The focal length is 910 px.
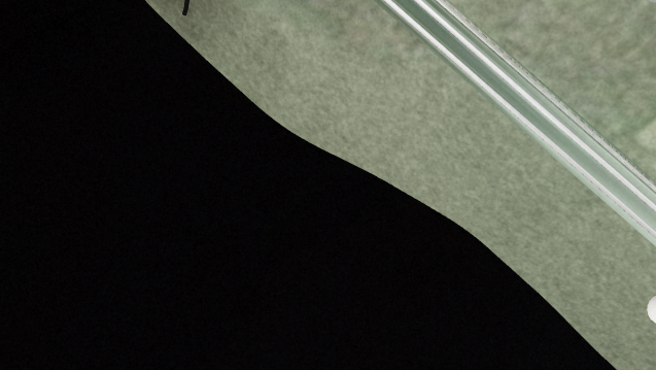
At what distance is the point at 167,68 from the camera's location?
5.674 ft

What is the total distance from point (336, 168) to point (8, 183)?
1.960 ft

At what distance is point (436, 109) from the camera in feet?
5.10

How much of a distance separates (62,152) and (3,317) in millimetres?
323

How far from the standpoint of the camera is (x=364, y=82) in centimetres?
160.8

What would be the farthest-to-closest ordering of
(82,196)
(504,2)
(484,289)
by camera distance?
(484,289)
(82,196)
(504,2)

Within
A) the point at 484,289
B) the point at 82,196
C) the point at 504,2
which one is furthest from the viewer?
the point at 484,289

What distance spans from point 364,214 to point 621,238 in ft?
1.47

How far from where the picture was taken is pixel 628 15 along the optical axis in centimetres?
125.5

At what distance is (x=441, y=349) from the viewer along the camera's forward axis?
150.6 centimetres

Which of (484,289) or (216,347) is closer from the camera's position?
(216,347)

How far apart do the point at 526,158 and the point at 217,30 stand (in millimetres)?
635

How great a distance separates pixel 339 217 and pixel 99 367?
510mm

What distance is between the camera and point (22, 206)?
1417 millimetres

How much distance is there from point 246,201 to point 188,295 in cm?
24.7

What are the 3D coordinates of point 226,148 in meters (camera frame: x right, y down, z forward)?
(-0.189, -0.067, 1.695)

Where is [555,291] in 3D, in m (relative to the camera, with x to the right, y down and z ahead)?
(0.419, 0.195, 1.664)

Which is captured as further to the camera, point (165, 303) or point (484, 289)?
point (484, 289)

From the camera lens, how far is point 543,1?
1.31 meters

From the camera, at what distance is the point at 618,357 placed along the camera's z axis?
5.509ft

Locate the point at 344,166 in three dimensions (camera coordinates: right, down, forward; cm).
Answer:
(3.2, -3.5, 173.8)

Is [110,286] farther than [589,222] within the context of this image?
No

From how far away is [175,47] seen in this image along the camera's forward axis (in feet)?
5.80
